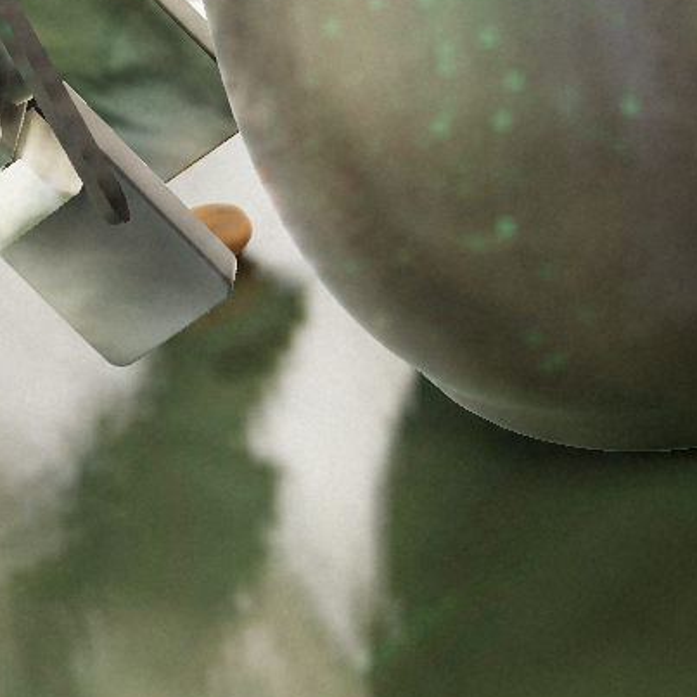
What's the distance from my viewpoint to point (23, 678)? I need it in cm. A rough figure will do. Tell me briefly.
Estimated at 53 cm.
Please compute the straight-line distance between point (151, 9) and point (661, 590). I need it in cm. A rough figure will do. Tell me briefly.
12 cm or so.
Estimate the distance from the camera to point (457, 386). I need it in cm. A rough figure will do. Tell me briefly.
About 53 cm from the camera.
Distance from camera: which is greater, point (509, 19) or point (80, 450)? Tell me briefly.
Point (80, 450), it's more distant.
What's the camera's distance to point (151, 9)? I need it in cm. A rough figure will do. Tell me briefly.
I'd estimate 58 cm.
For this image, determine the depth of point (533, 517). I need it in cm. A rough figure will do. Tell me briefly.
Depth: 53 cm.
Guess how far point (661, 590) is from the lens. I need it in cm. A rough figure will do. Tell me briefly.
About 52 cm.
